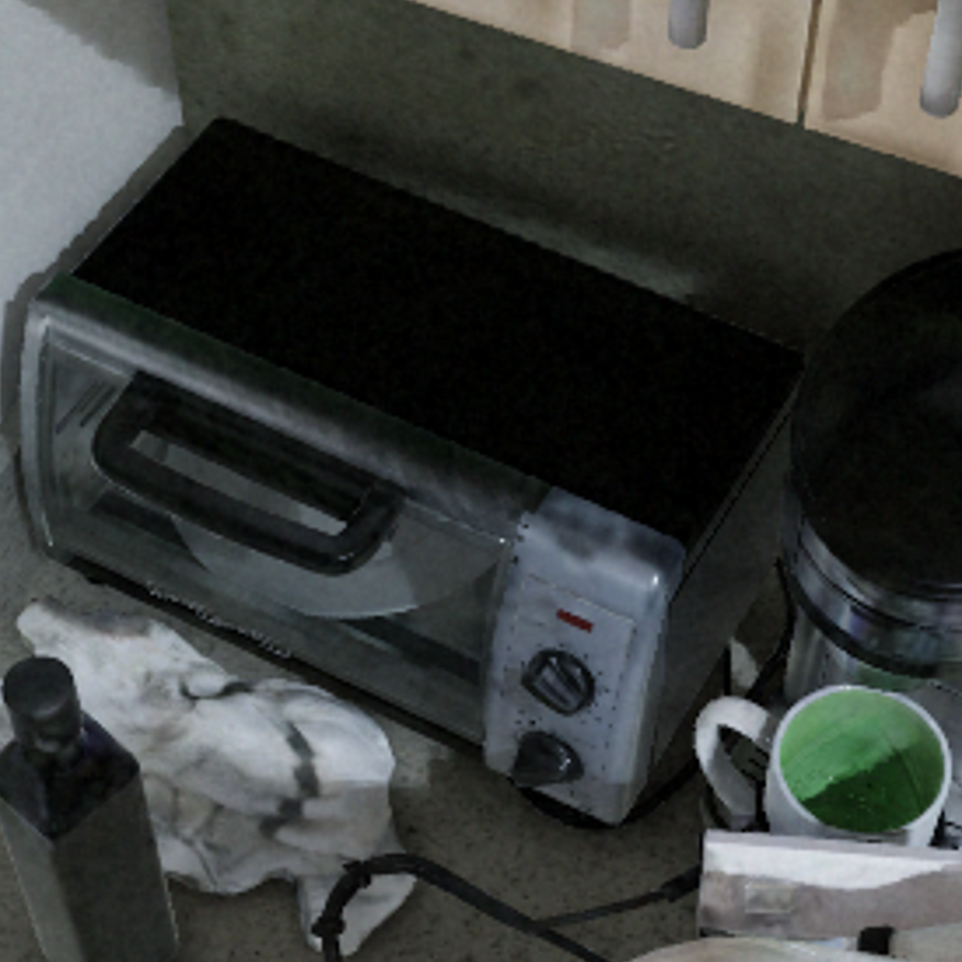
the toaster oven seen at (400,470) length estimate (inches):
16.4
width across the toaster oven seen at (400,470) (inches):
11.0
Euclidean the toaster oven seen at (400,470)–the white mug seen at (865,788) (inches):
11.3
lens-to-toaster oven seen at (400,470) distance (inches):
44.3
